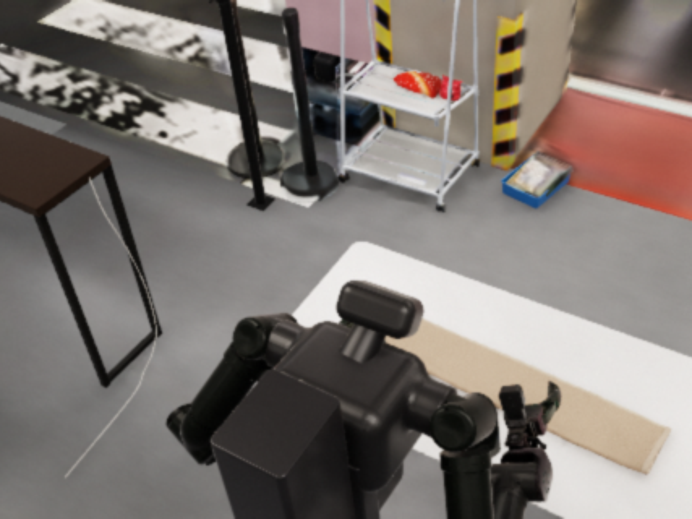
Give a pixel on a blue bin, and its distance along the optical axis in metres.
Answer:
(538, 184), 4.036 metres

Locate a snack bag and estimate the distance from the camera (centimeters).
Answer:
(428, 80), 395.6 centimeters

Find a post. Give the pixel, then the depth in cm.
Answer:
[310,192], 421.9 cm

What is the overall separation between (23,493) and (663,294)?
2586 millimetres

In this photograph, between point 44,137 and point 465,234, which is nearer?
point 44,137

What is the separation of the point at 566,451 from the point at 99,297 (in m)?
2.348

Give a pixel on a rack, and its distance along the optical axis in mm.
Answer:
(430, 171), 4187 mm

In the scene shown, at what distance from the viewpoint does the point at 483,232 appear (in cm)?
395.7

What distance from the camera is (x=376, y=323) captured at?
1.598m

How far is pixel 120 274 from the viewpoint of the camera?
3927 millimetres

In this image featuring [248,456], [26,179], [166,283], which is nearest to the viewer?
[248,456]

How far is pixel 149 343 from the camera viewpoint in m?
3.588

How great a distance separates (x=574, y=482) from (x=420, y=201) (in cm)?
222.4

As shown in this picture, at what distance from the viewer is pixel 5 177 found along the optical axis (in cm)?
296.9

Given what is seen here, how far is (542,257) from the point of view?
12.507 feet

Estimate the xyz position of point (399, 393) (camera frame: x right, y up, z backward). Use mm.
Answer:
(96, -239, -1570)

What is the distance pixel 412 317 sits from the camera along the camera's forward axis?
5.223 ft

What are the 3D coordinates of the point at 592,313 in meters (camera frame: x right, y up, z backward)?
(0.997, -0.220, -3.545)

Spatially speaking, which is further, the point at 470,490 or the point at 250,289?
the point at 250,289

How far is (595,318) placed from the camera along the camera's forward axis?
3.524 meters

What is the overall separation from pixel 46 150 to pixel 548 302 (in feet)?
6.680
